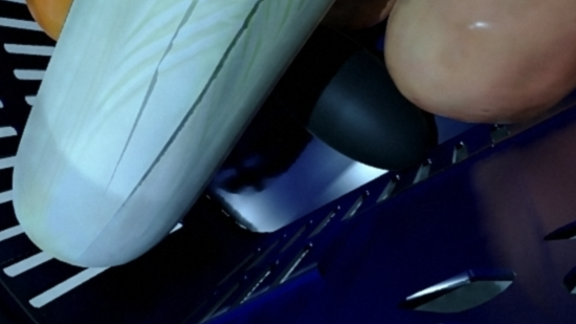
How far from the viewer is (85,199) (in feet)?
0.69

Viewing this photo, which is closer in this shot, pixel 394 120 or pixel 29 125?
pixel 29 125

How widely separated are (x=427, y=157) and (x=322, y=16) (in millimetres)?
103

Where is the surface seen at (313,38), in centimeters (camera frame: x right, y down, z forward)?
(1.1, -5.8, 31.2)

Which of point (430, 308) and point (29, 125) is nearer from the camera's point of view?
point (29, 125)

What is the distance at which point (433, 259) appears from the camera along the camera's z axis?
139 mm

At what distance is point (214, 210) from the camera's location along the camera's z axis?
1.185 ft

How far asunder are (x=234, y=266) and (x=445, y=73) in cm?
14.0

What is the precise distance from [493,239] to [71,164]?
5.34 inches

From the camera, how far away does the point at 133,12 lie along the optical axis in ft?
0.66

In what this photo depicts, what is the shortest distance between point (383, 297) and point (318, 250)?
91 mm

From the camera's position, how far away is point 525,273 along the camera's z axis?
0.350 feet

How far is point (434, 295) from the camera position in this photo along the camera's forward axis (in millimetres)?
123

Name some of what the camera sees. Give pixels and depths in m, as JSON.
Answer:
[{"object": "brown potato", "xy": [536, 22], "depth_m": 0.203}]

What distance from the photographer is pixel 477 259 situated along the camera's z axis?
12.4 cm

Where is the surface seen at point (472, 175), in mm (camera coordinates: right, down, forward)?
(54, 4, 203)

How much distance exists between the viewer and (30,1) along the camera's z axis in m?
0.28
